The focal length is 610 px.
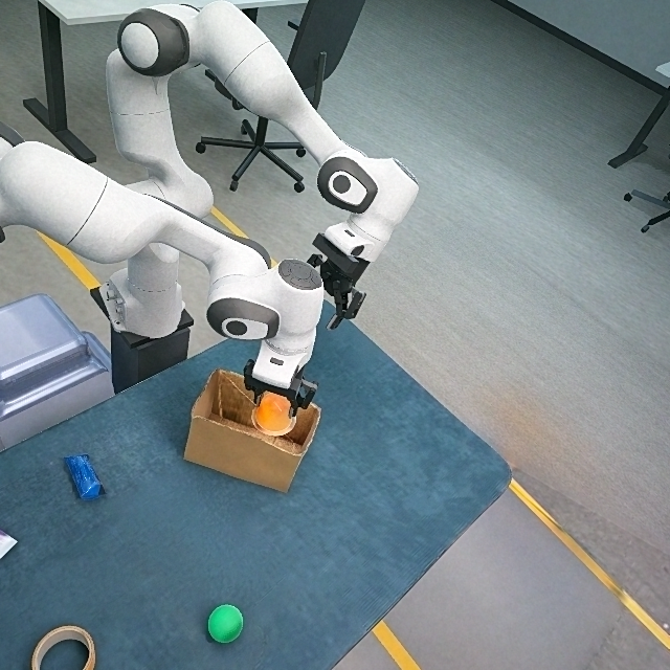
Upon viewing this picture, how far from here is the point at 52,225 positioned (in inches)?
30.07

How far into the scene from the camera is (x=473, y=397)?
103.70 inches

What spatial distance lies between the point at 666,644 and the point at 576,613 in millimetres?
329

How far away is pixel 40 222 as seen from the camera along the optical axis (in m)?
0.762

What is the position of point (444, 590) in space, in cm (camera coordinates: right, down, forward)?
(36.2, 84.8, 200.9)

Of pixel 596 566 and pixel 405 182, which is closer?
pixel 405 182

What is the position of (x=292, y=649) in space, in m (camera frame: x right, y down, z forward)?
(-0.075, 0.558, 1.075)

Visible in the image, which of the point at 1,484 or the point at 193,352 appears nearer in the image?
the point at 1,484

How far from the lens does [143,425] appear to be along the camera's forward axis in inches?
51.21

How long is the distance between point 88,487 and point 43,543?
0.119 metres

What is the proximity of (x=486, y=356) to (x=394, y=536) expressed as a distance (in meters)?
1.695

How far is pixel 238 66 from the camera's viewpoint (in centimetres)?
101.4

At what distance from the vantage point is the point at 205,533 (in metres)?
1.177

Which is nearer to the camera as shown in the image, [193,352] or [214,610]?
[214,610]

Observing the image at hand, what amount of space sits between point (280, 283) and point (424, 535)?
695 mm

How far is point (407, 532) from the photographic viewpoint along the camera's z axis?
128.6 cm

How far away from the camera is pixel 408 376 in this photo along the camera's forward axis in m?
1.590
